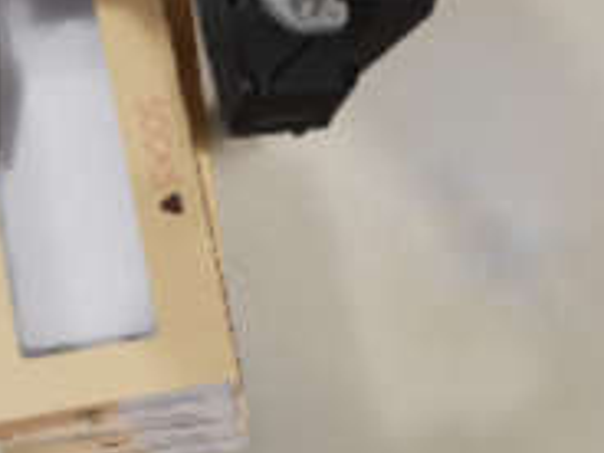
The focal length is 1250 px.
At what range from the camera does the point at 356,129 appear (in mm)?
603

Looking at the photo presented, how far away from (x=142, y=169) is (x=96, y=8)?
64mm

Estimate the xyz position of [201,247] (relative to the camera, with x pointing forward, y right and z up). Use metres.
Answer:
(0.430, -0.035, -0.007)

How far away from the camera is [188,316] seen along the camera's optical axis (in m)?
0.42

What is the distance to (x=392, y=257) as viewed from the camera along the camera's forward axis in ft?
1.92

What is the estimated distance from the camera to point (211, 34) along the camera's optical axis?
11.05 inches

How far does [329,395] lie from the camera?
0.56m

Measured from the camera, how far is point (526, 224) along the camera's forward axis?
1.962 ft

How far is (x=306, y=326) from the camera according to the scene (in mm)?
570

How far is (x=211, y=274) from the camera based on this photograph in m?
0.43

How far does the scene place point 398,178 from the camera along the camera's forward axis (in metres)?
0.60

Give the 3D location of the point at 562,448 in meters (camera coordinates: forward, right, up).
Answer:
(0.567, 0.117, -0.100)

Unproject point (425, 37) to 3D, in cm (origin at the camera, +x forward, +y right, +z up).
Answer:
(62.3, 6.0, 9.2)
